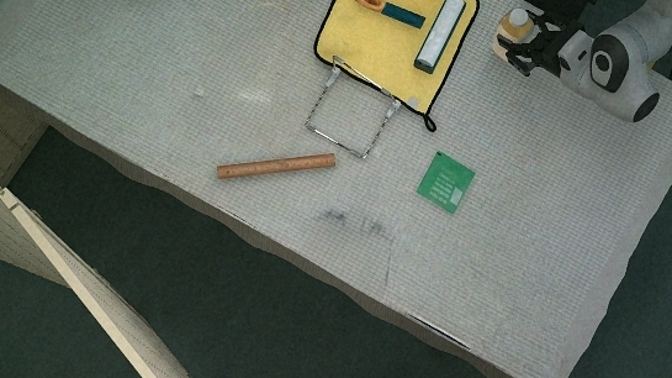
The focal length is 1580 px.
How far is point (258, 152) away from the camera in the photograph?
3.179 m

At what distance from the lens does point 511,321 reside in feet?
10.242

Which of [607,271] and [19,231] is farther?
[607,271]

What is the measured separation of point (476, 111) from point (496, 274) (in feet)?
1.106

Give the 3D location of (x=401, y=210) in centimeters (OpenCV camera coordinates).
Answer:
(13.1, 4.3, 316.4)

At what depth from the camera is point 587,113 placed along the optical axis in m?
3.227

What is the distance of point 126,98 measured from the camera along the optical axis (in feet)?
10.476

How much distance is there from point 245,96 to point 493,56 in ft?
1.693

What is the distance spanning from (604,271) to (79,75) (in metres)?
1.128

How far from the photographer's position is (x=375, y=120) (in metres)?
3.204

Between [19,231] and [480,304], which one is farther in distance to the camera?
[480,304]

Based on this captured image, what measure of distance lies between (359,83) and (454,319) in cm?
51.7

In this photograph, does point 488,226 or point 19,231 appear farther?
point 488,226

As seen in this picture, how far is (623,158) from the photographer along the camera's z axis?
3.208 m

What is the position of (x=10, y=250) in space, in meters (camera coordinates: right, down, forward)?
(-0.707, 0.133, 3.425)

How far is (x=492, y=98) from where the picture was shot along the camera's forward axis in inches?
126.99

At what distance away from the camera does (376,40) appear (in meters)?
3.238
